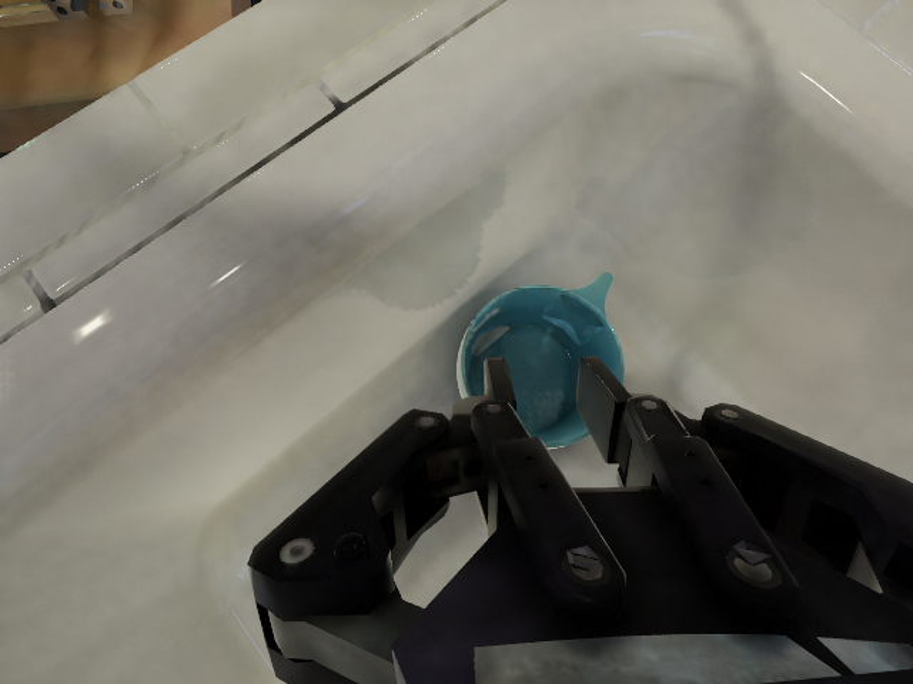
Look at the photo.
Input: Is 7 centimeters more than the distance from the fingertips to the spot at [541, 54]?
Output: no
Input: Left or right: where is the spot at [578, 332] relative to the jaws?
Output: Right, judging by the image.
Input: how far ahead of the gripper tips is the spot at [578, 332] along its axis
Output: 5.5 inches from the fingertips.
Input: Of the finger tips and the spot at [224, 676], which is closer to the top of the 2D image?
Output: The finger tips are closer to the top edge than the spot at [224, 676].
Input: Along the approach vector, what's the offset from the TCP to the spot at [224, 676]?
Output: Around 0.6 inches forward.
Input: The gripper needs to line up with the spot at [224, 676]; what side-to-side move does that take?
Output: Estimate: 6.2 inches to the left.
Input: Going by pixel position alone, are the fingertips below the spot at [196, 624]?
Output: No.
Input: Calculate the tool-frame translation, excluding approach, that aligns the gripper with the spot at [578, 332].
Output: You'd move 2.1 inches to the right and 1.2 inches down.
